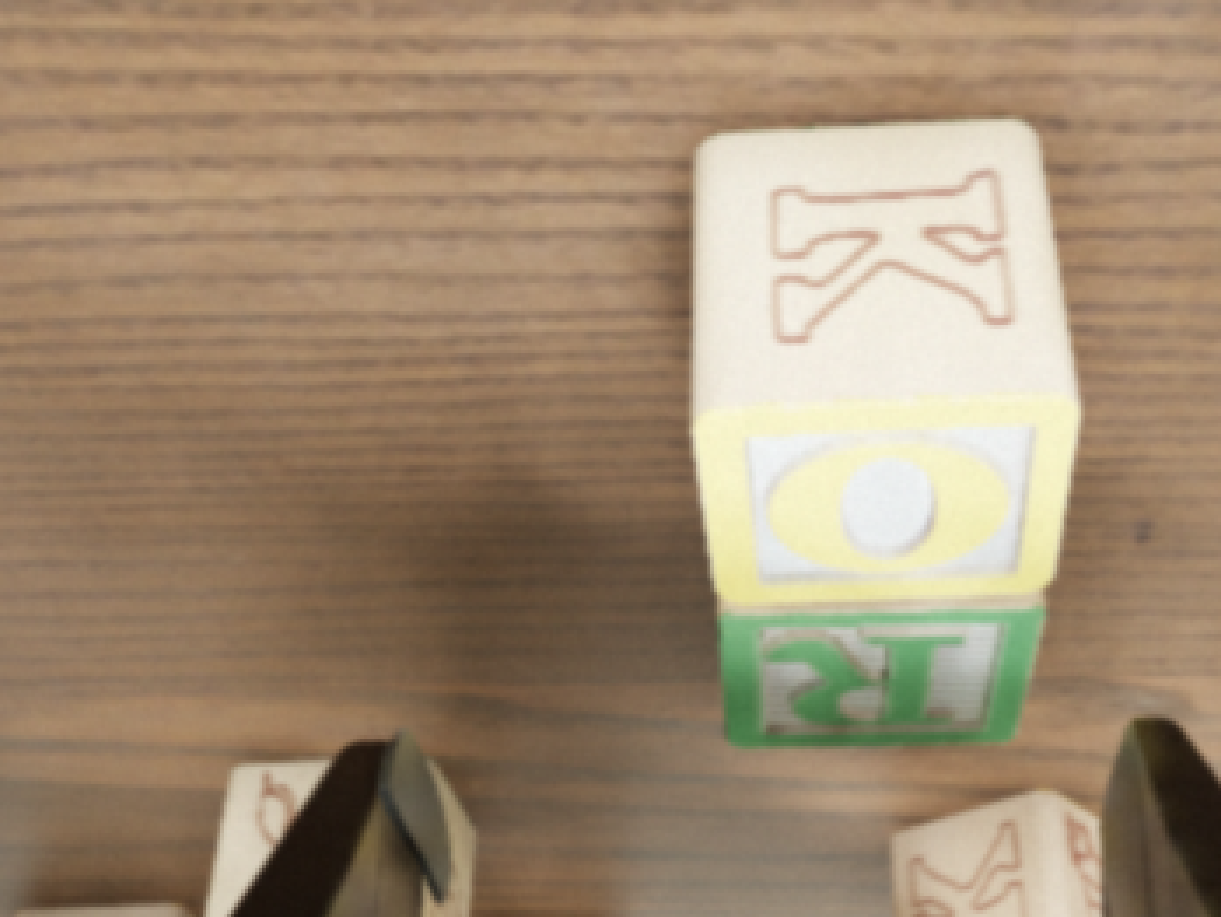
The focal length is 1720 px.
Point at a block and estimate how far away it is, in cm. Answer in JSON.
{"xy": [928, 327], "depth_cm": 13.4}
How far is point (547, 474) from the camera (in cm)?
19.1
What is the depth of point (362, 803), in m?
0.116
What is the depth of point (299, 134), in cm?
14.9
